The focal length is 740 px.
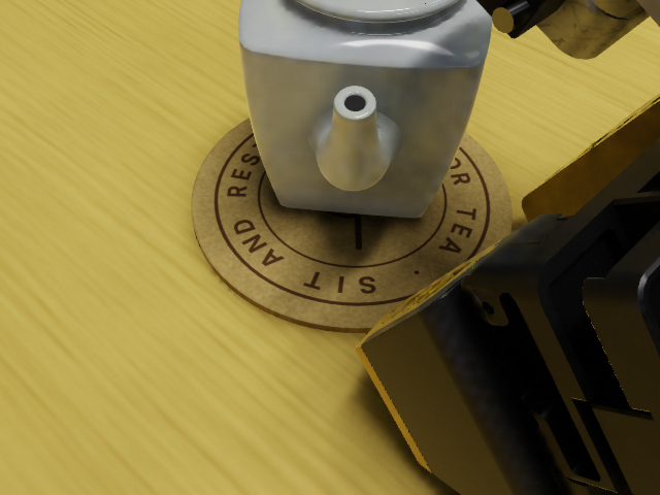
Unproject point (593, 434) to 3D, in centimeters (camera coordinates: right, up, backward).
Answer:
(4.3, -3.0, -12.1)

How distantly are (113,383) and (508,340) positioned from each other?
0.11 metres

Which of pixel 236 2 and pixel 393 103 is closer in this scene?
pixel 393 103

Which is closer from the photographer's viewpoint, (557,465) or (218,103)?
(557,465)

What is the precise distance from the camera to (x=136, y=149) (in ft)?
0.82

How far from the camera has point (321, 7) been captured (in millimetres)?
170

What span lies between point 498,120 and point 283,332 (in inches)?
4.57

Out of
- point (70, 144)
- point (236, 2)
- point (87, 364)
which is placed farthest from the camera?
point (236, 2)

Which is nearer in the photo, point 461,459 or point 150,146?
point 461,459

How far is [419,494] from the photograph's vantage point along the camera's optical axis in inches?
6.90

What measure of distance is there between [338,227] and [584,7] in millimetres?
112

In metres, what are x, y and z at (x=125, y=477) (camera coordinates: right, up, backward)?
(-0.049, -0.055, -0.176)

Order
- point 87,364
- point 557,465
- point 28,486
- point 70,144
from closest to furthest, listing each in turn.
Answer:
point 557,465
point 28,486
point 87,364
point 70,144

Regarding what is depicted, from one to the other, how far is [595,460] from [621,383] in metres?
0.02

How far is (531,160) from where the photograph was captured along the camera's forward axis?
0.25 m

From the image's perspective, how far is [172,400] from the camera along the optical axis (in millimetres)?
189

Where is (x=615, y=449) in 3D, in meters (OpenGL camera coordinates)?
(0.046, -0.032, -0.119)

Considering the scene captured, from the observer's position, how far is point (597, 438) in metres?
0.12

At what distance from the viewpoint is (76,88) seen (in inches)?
10.57

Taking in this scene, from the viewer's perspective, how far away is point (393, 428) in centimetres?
18.6

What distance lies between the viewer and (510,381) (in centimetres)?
13.2

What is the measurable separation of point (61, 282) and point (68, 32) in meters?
0.12

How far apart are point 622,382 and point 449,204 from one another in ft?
0.42
